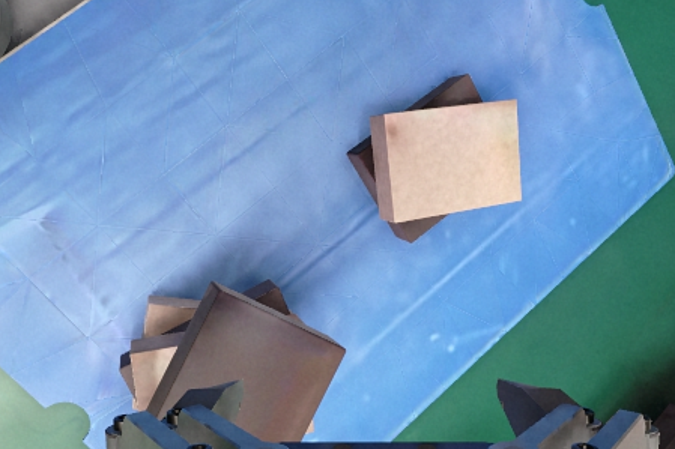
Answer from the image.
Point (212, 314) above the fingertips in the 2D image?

Yes.

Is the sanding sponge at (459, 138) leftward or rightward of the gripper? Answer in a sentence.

Aligning the TCP with the sanding sponge at (459, 138) requires a shift to the right.

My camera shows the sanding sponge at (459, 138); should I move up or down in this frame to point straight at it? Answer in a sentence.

In my own camera frame, to point at the sanding sponge at (459, 138) I have to go up.

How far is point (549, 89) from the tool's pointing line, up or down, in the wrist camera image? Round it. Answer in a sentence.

The TCP, moving up or down in the tool frame to center on point (549, 89), needs to go 0.16 meters up.

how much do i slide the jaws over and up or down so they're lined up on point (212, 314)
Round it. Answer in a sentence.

Before approaching point (212, 314), the arm must first move 0.07 meters to the left and 0.02 meters up.

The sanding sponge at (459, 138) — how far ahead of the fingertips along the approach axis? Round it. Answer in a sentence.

Counting only the direction the gripper points, the sanding sponge at (459, 138) is ahead of the jaw tips by 0.14 meters.

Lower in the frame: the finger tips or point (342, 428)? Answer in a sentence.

Point (342, 428) is lower in the frame.

